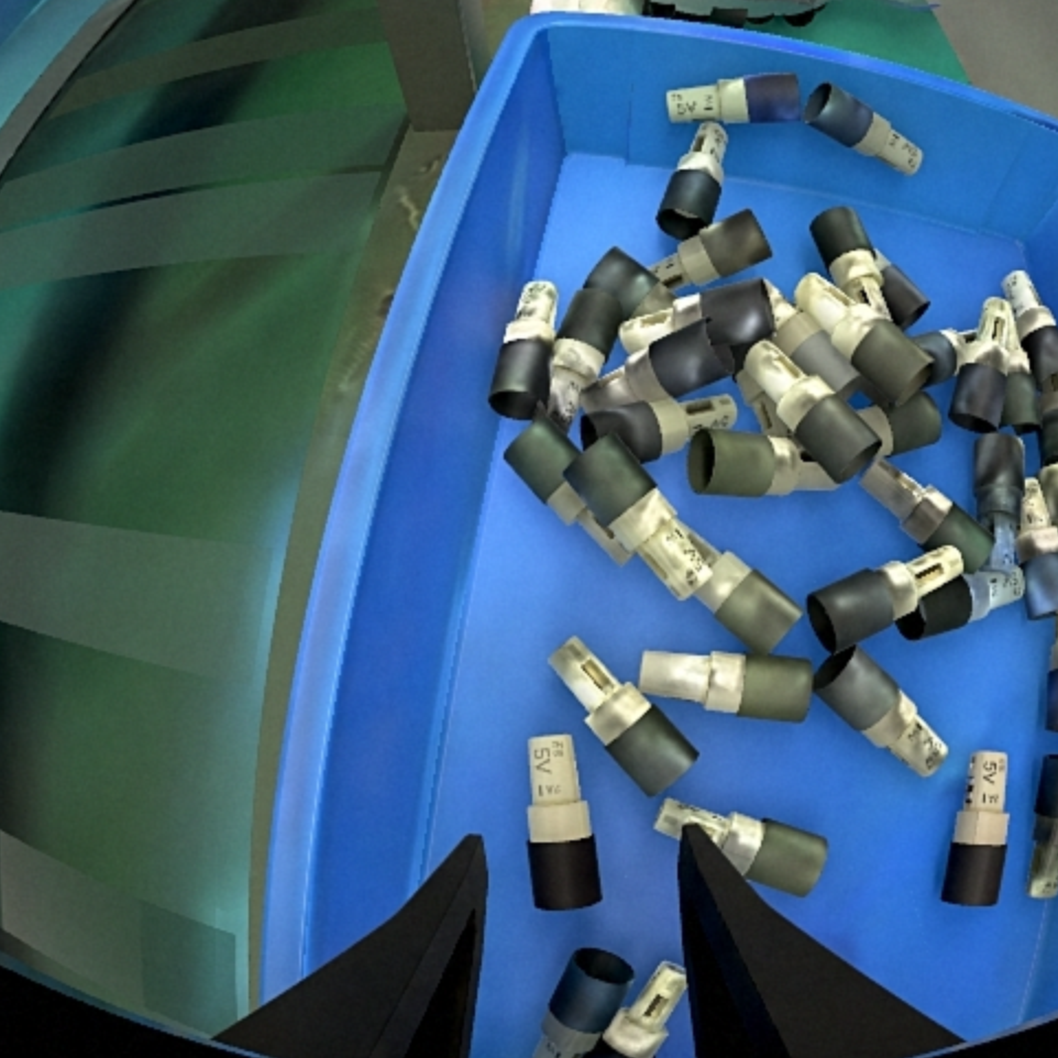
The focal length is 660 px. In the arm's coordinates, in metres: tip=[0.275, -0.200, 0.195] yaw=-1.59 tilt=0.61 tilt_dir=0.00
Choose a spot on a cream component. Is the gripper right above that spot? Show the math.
Cream component: at (555, 792)
Where the gripper would land: (589, 791)
Error right in the image: about -0.011 m
Error up in the image: about 0.002 m
Image right, in the arm's axes = (cos(yaw), sin(yaw)) = (cos(-1.59), sin(-1.59)) = (-0.019, -1.000)
Image up, in the arm's axes = (-sin(yaw), cos(yaw)) = (1.000, -0.019)
Move = error right * image right + error up * image up = -0.011 * (-0.019, -1.000) + 0.002 * (1.000, -0.019) = (0.002, 0.011) m
New position = tip + move = (0.275, -0.200) + (0.002, 0.011) = (0.277, -0.189) m
Distance to move = sqrt(0.002^2 + 0.011^2) = 0.011 m
Lined up (within 0.02 m)? 0.011 < 0.02, so yes
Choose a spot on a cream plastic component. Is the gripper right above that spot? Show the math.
Cream plastic component: at (984, 779)
Where the gripper would land: (589, 791)
Error right in the image: about 0.142 m
Error up in the image: about -0.005 m
Image right, in the arm's axes = (cos(yaw), sin(yaw)) = (cos(-1.59), sin(-1.59)) = (-0.019, -1.000)
Image up, in the arm's axes = (-sin(yaw), cos(yaw)) = (1.000, -0.019)
Move = error right * image right + error up * image up = 0.142 * (-0.019, -1.000) + (-0.005) * (1.000, -0.019) = (-0.008, -0.142) m
New position = tip + move = (0.275, -0.200) + (-0.008, -0.142) = (0.267, -0.342) m
Distance to move = sqrt((-0.008)^2 + (-0.142)^2) = 0.142 m
Lined up (within 0.02 m)? 0.142 >= 0.02, so no
